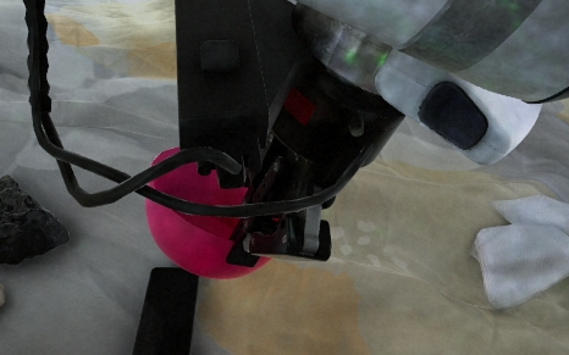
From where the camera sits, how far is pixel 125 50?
0.907m

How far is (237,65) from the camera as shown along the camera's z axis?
0.846 ft

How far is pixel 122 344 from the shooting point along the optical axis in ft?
1.654

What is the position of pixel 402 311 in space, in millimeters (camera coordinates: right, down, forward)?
(97, 111, 527)

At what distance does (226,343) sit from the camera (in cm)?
53.0

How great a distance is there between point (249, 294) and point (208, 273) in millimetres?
134

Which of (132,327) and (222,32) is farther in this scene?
(132,327)

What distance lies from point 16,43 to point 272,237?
0.722m

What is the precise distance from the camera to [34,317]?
51.0cm

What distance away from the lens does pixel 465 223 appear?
646 millimetres

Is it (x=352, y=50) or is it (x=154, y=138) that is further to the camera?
(x=154, y=138)

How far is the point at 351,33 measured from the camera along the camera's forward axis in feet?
0.920

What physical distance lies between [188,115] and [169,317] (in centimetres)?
31.1

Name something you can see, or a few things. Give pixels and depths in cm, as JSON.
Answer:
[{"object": "crumpled white napkin", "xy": [514, 278], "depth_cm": 57.1}, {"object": "black power brick", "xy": [165, 300], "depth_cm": 52.7}]

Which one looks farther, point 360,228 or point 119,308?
point 360,228

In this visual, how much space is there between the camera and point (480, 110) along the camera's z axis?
0.908ft

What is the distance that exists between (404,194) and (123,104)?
14.24 inches

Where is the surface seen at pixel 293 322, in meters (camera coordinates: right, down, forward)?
(0.008, 0.127, 0.550)
